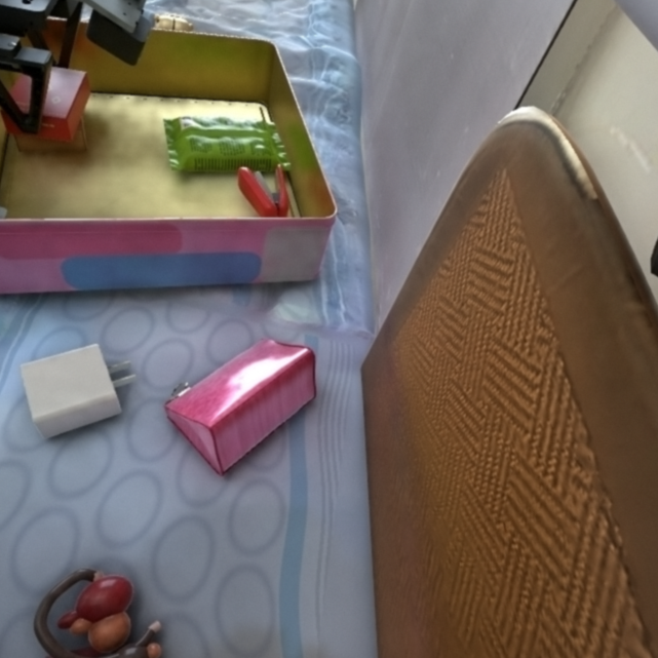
Question: what depth is the red small stapler near 254,181 at
Answer in inches. A rough figure will do.
Answer: 18 in

Question: what depth is the pink triangular pouch near 253,410 at
Answer in inches. A rough figure will do.
Answer: 12 in

Question: what depth is the green snack packet near 218,138 at
Answer in inches. A rough figure will do.
Answer: 19 in

Question: what depth is the point at 384,281 at
Answer in inches. A rough figure will do.
Answer: 18 in

Question: what depth is the white charger plug near 61,377 at
Answer in inches. A rough figure will do.
Answer: 12 in

Question: what depth is the point at 395,122 at
Answer in inches. A rough figure will do.
Answer: 20 in

Question: Would you say the point at 640,278 sits under 4 in away from the camera?
Answer: no

Question: I'd like the distance from the camera to the point at 609,643. Answer in inches. A rough figure will do.
Answer: 5 in

